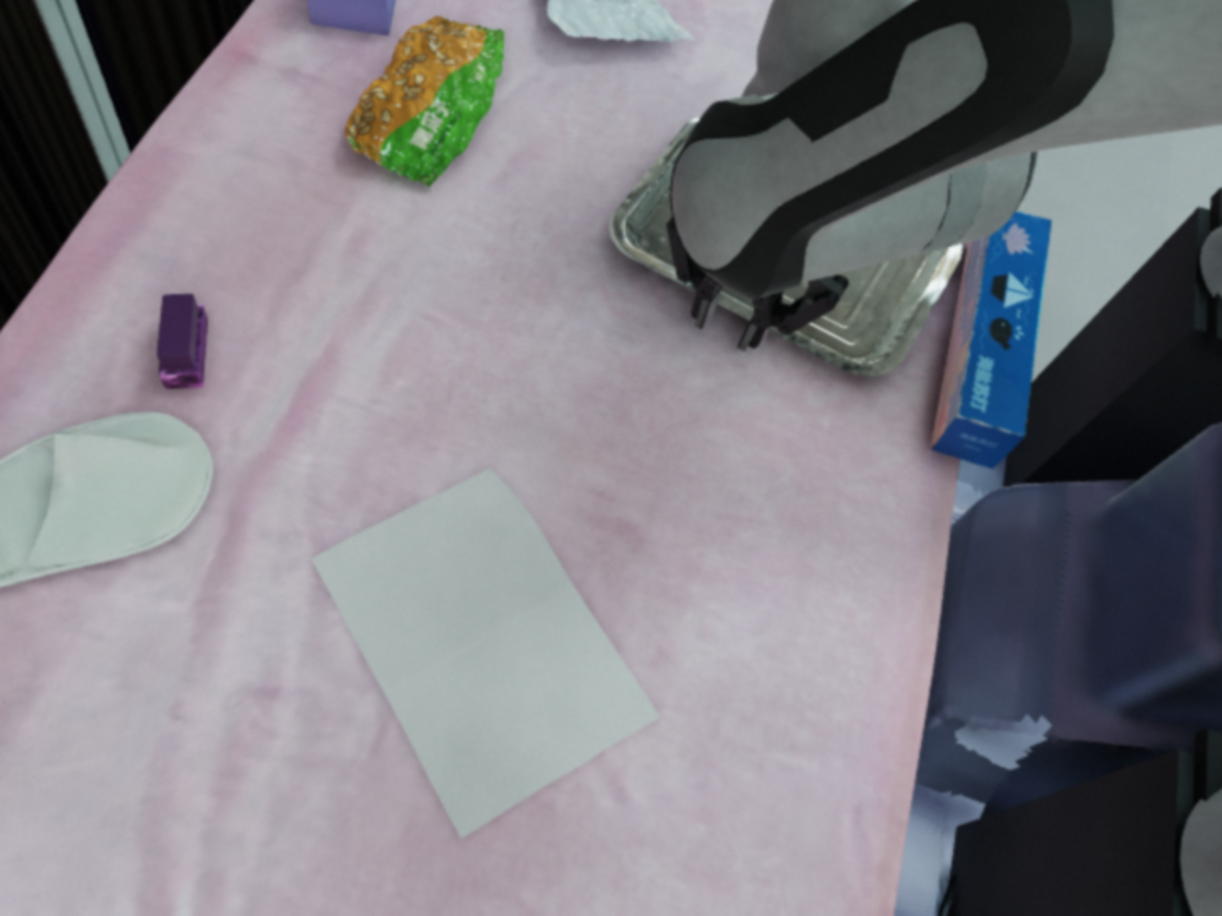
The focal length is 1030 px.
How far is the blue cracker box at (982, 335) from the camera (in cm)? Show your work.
Real size ≈ 6.7 cm
Edges: (951, 330), (1036, 345)
Size in pixels = √((1036 − 951)² + (345 − 330)²) = 86 px
Distance = focal length × real size / size in pixels = 1030 × 6.7 / 86 = 80.2 cm
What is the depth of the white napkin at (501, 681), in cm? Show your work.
Real size ≈ 20.9 cm
Edges: (400, 514), (560, 777)
Size in pixels = √((560 − 400)² + (777 − 514)²) = 308 px
Distance = focal length × real size / size in pixels = 1030 × 20.9 / 308 = 69.9 cm
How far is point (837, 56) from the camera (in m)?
0.413
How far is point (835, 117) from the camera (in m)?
0.415
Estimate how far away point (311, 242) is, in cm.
86.0
